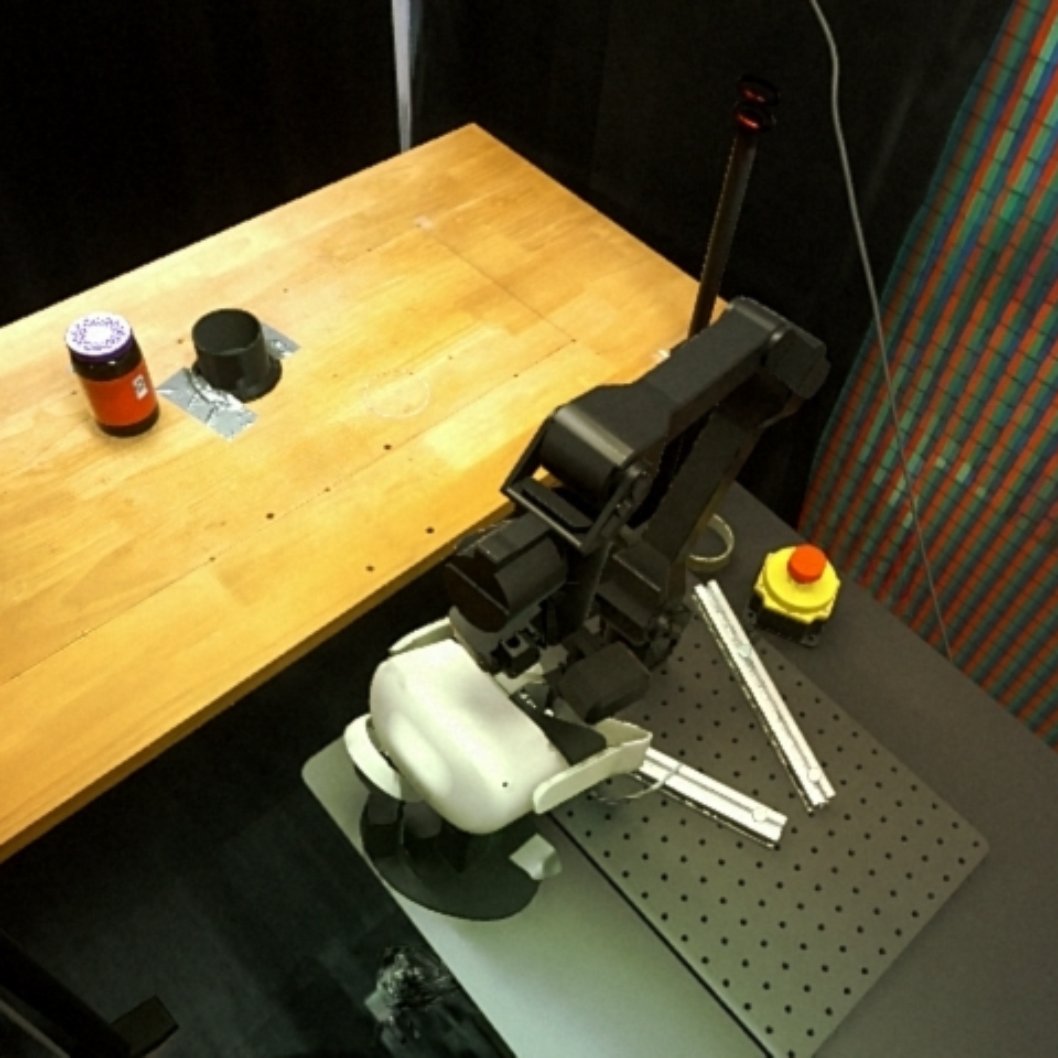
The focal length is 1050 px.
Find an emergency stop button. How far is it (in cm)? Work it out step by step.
Position in the image: (807, 580)
Opposite edges: (756, 576), (830, 605)
Span in pixels = sqrt((830 - 756)^2 + (605 - 576)^2) = 79 px
Physical span ≈ 8.5 cm
Distance = focal length * physical span / span in pixels = 1050 * 8.5 / 79 = 113.0 cm
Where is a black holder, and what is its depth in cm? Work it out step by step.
Position in the image: (230, 344)
Opposite edges: (236, 308), (236, 400)
Span in pixels = 400 - 308 = 92 px
Physical span ≈ 11.0 cm
Distance = focal length * physical span / span in pixels = 1050 * 11.0 / 92 = 125.5 cm
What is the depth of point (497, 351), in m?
1.354
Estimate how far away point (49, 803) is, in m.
0.946
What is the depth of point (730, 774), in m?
1.040
